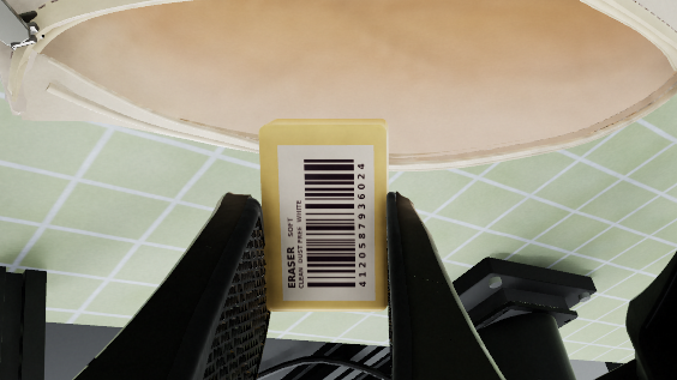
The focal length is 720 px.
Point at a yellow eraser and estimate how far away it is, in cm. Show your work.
Pixel: (299, 173)
Edge pixels: (323, 118), (323, 311)
Span in the image = 311 - 118 = 193 px
Physical span ≈ 3.3 cm
Depth = focal length * physical span / span in the image = 720 * 3.3 / 193 = 12.3 cm
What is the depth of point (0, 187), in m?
0.318
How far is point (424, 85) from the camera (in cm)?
23.3
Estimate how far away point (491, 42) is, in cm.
25.0
